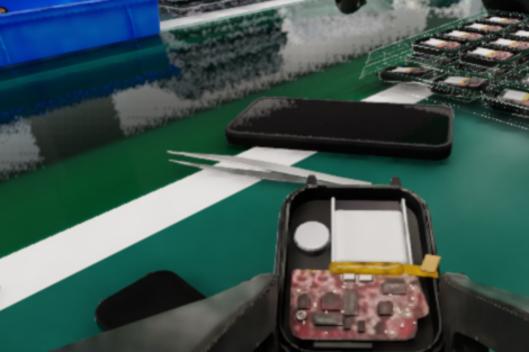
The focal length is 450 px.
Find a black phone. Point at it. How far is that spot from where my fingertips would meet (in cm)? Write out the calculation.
Where the fingertips would meet: at (357, 302), depth: about 9.8 cm
Black phone: at (413, 138), depth: about 30.8 cm
Forward = object depth - fingertip depth = 30.8 - 9.8 = 21.0 cm
Right of the fingertips: about 5.4 cm
Down from the fingertips: about -6.7 cm
Total distance = sqrt(forward^2 + right^2 + down^2) = sqrt(21.0^2 + 5.4^2 + (-6.7)^2) = 22.7 cm
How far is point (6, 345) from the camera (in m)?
0.183
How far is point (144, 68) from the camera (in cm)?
50.1
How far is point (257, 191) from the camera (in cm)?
27.7
